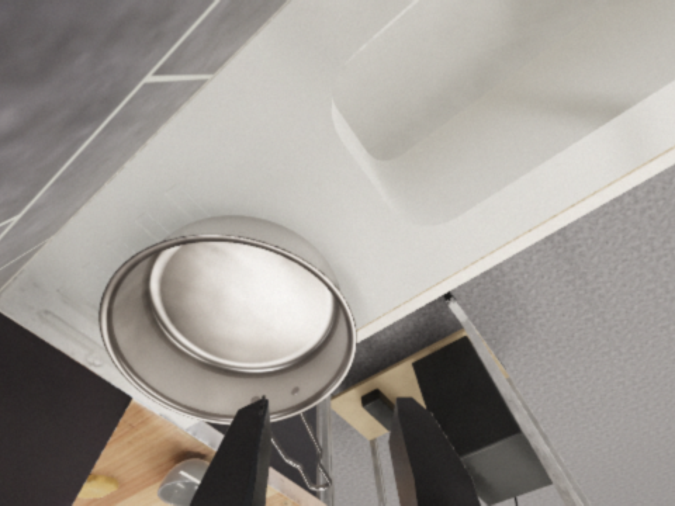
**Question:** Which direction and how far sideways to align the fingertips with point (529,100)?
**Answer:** Should be 0.099 meters to the right.

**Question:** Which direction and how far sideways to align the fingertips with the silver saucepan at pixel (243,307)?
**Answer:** Should be 0.040 meters to the left.

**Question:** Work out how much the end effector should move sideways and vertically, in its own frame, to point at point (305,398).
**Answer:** It's 0.011 meters to the left and 0.022 meters down in the gripper's frame.

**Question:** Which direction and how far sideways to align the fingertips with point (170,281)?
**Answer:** Should be 0.071 meters to the left.

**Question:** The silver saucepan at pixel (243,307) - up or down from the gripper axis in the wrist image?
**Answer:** Up in the wrist-cam view.

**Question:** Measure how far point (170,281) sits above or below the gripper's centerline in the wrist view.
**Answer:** Nudge it 0.025 meters up.

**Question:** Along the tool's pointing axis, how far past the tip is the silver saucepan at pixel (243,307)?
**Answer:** Estimated 0.050 meters.

